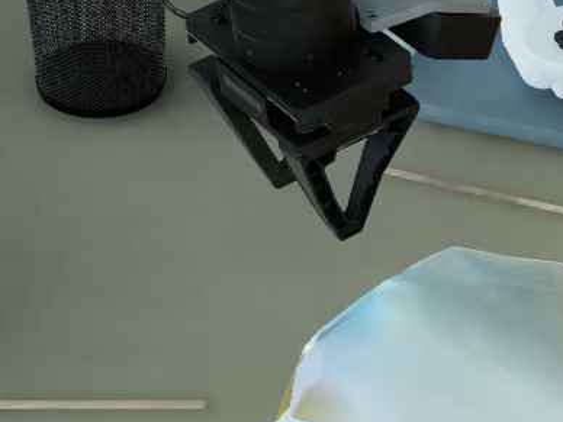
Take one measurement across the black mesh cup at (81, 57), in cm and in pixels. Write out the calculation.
True span ≈ 8.1 cm
Edge pixels: (33, 57), (165, 57)
Apparent span = 165 − 33 = 132 px
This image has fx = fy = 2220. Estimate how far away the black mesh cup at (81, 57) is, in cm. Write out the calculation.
Distance from the camera = focal length × true span / apparent span = 2220 × 8.1 / 132 = 136.2 cm
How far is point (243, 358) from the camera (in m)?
1.205
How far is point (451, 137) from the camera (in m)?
1.380
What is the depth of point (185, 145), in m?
1.361
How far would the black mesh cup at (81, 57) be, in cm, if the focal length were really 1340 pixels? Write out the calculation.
Distance from the camera = focal length × true span / apparent span = 1340 × 8.1 / 132 = 82.2 cm
